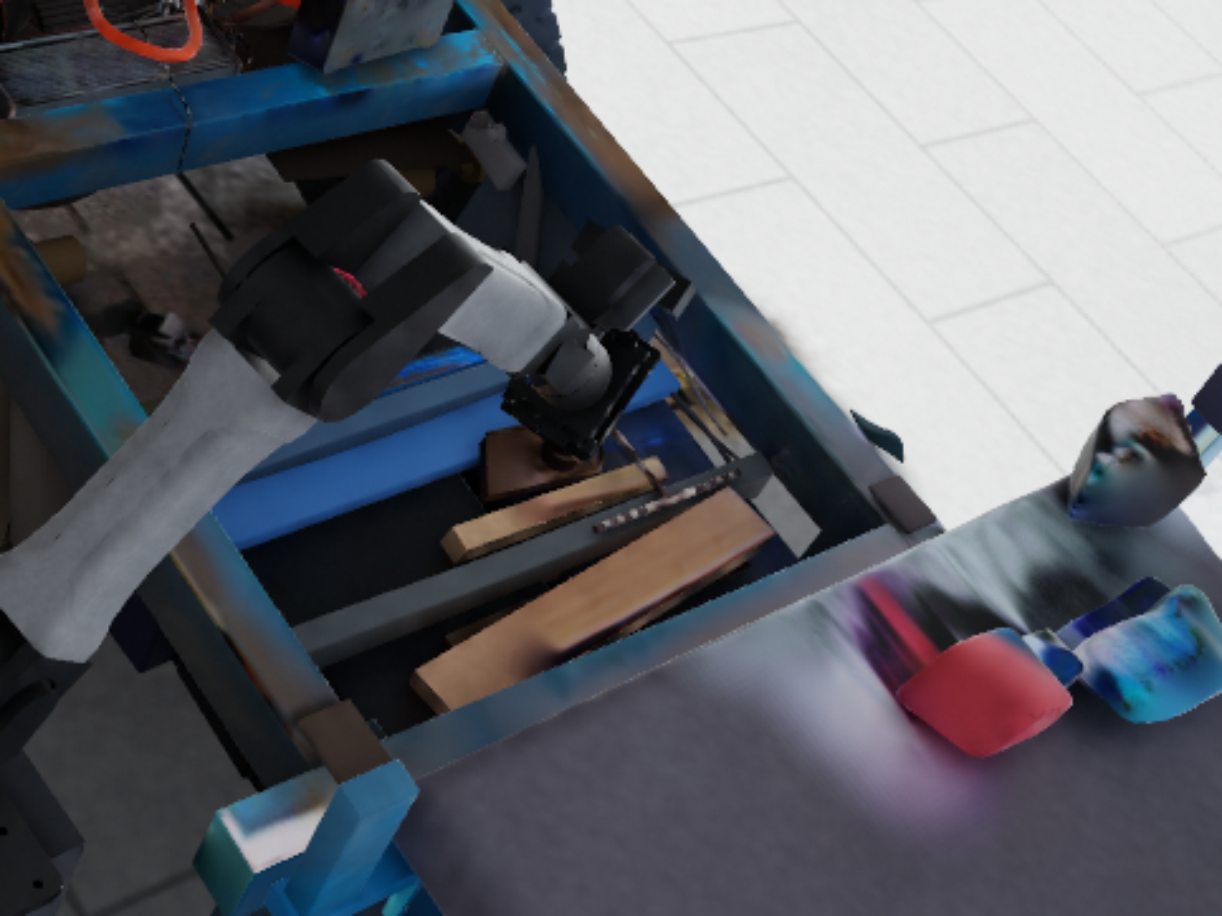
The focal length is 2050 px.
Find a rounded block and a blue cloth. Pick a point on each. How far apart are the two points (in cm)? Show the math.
Rounded block: at (1119, 454), depth: about 152.3 cm
Blue cloth: at (1172, 651), depth: about 144.4 cm
Difference across the image: about 14.2 cm
Depth difference = 152.3 - 144.4 = 7.9 cm
Straight-line distance = sqrt(difference across the image^2 + depth difference^2) = sqrt(14.2^2 + 7.9^2) = 16.2 cm
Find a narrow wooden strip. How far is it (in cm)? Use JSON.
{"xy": [474, 545], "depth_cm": 163.3}
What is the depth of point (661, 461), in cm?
182.0
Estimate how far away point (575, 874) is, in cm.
121.1
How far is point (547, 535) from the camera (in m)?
1.673
